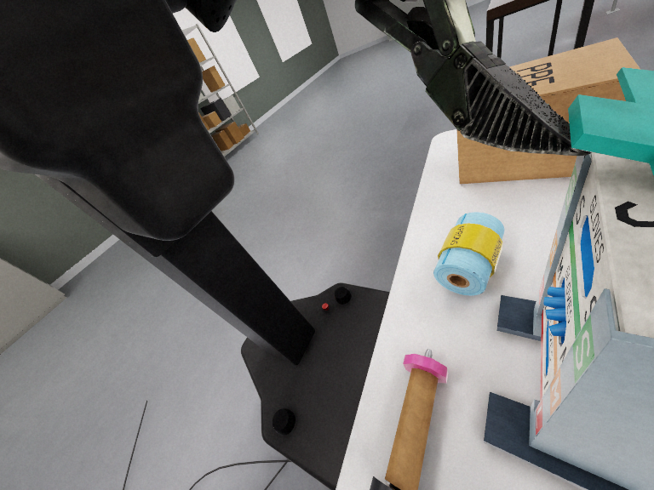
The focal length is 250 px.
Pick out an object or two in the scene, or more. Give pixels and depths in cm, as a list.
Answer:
- sleeve [474,236]: 34.8 cm
- apron roll [467,267]: 32.6 cm
- end disc [409,364]: 30.0 cm
- medium glove box [559,300]: 19.4 cm

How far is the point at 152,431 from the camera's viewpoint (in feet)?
4.240

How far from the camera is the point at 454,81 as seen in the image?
127 mm

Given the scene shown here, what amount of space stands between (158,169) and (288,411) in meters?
0.777

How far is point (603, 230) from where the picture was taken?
0.414 ft

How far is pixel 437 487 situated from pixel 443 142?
0.719m

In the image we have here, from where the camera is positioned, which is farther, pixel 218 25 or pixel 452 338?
pixel 218 25

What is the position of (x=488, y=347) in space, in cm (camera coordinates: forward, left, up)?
(31.6, -20.4, -13.0)

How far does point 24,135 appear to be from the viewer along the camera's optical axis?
0.756 feet

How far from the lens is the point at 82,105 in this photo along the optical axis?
10.00 inches

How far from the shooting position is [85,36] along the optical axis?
25.0 centimetres

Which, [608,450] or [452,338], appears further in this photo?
[452,338]

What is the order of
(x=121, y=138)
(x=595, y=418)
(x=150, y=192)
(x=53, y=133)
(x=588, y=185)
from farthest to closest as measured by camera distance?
1. (x=150, y=192)
2. (x=121, y=138)
3. (x=53, y=133)
4. (x=588, y=185)
5. (x=595, y=418)

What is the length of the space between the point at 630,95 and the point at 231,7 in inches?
20.84

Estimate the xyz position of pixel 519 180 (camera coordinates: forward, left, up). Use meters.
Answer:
(0.489, -0.376, 0.126)

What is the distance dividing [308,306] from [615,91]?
100.1 cm

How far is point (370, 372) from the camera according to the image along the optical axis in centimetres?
34.9

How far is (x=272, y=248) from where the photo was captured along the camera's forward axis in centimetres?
204.7
